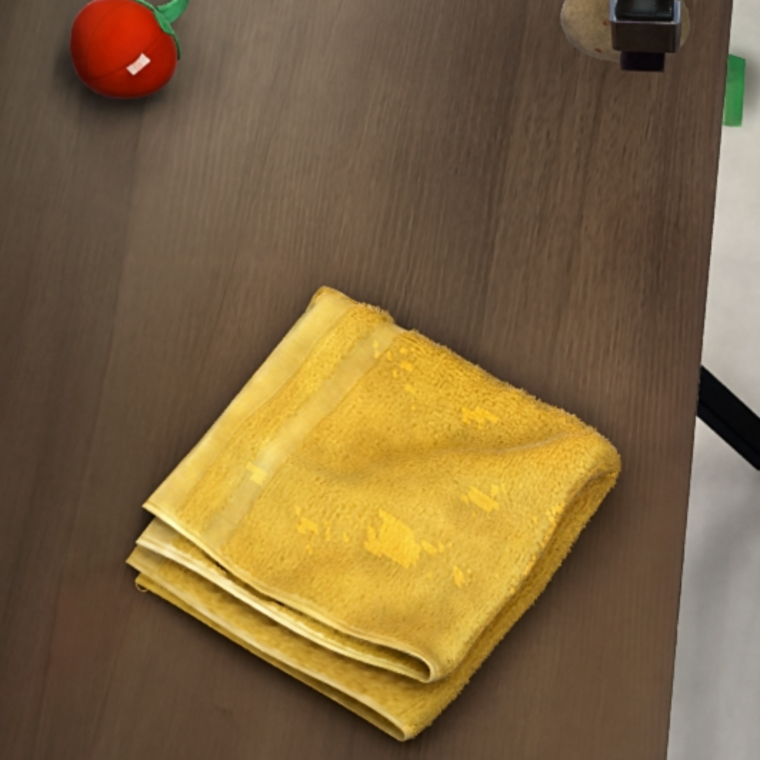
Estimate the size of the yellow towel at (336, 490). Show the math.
True size: about 17.5 cm
Endpoints: (216, 421), (534, 604)
Size in pixels = sqrt((534 - 216)^2 + (604 - 421)^2) = 367 px
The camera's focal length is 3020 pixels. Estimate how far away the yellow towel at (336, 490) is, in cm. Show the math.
Depth = focal length * true size / size in pixels = 3020 * 17.5 / 367 = 144.0 cm
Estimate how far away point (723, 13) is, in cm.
157.6
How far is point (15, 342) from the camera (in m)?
1.467
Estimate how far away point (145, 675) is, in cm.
137.0
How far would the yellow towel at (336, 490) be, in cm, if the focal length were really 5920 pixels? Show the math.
Depth = focal length * true size / size in pixels = 5920 * 17.5 / 367 = 282.3 cm
